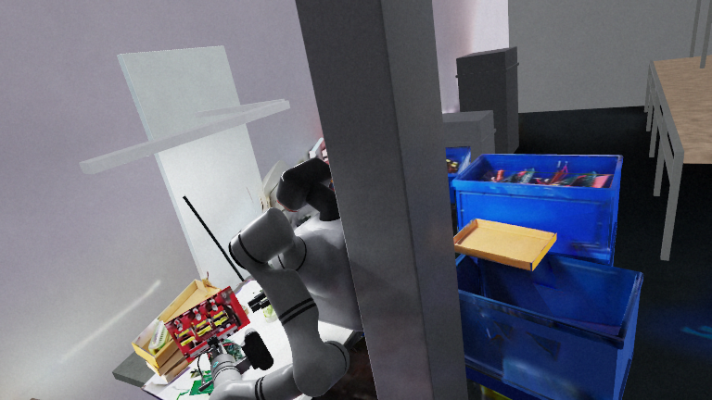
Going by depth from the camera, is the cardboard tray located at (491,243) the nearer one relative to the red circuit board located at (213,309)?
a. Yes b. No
b
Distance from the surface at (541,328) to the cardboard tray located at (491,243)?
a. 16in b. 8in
a
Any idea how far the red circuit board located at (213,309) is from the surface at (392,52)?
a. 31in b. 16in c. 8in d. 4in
a
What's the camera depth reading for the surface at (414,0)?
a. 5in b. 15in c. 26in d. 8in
c
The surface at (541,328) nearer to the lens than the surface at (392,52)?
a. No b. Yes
a
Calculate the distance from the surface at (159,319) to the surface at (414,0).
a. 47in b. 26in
a
